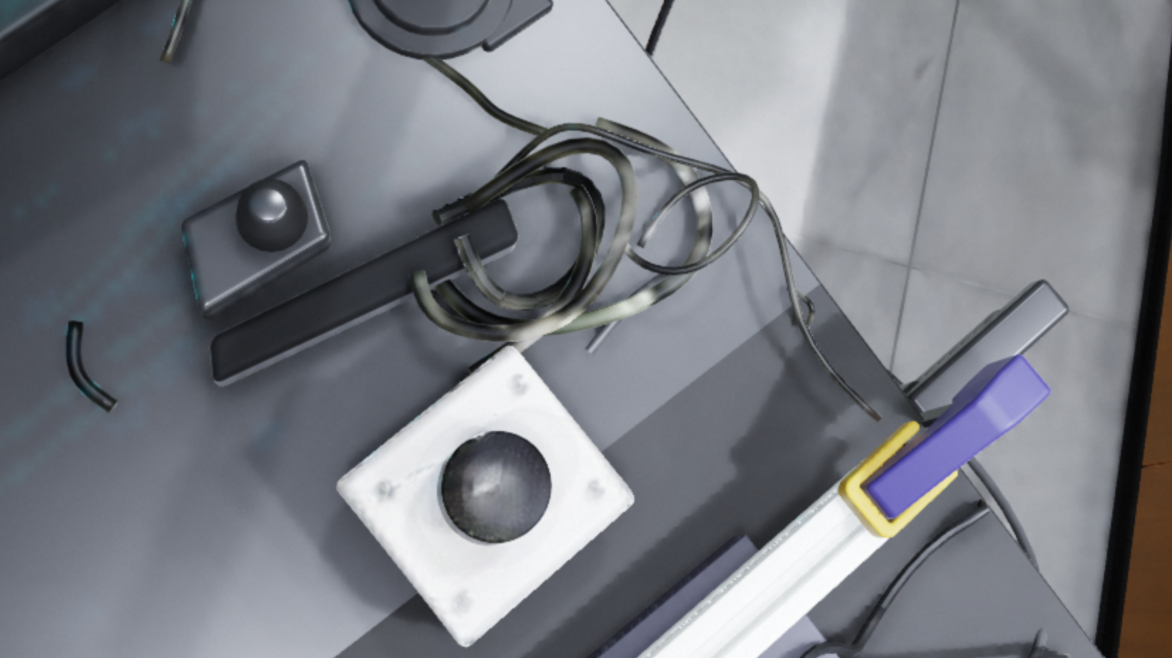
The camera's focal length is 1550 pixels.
Looking through the camera, the black bar seen at (329, 299) is about 597 mm away.
The longest side of the small grey box seen at (258, 250) is approximately 55 mm.
To grasp the small grey box seen at (258, 250), the gripper must open about 38 mm.
